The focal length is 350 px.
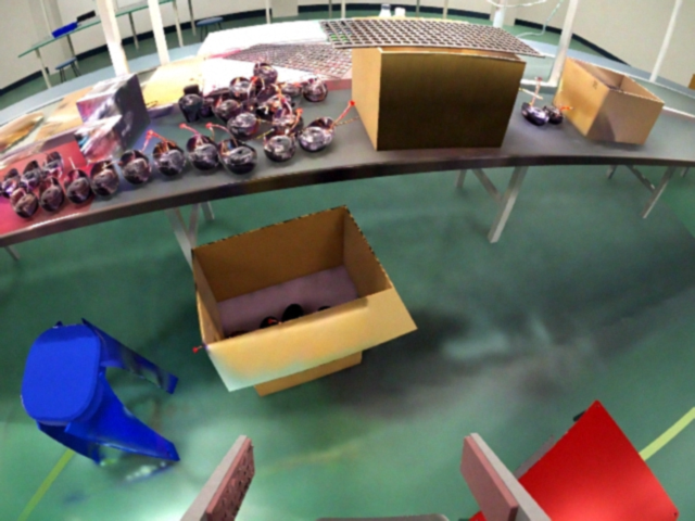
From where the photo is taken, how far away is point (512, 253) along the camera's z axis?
5.234 ft

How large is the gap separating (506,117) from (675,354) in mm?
1598

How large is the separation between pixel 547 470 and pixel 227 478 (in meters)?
1.001

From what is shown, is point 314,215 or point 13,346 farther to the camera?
point 13,346

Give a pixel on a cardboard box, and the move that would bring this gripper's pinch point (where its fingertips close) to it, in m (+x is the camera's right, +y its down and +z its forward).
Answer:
[291, 251], offset (-0.172, -0.116, 0.909)

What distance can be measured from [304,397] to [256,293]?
39.5cm

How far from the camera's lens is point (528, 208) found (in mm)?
1815

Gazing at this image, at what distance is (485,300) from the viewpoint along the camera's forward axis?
1.422 meters

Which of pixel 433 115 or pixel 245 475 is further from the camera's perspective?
pixel 433 115

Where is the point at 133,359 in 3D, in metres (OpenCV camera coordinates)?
(-0.674, 0.312, 0.945)

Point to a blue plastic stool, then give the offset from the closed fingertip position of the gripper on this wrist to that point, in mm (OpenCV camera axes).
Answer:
(87, 404), offset (-638, 261, 511)

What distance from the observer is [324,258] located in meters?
1.136

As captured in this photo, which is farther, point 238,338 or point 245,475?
point 238,338

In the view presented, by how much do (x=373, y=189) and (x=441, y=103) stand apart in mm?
1233

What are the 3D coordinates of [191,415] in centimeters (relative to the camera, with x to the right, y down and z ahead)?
(-54.8, 54.4, 108.4)

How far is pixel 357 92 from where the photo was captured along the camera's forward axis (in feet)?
2.586

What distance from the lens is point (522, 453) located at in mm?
1003

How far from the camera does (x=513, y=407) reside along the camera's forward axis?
1.116 meters

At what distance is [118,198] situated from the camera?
24.33 inches
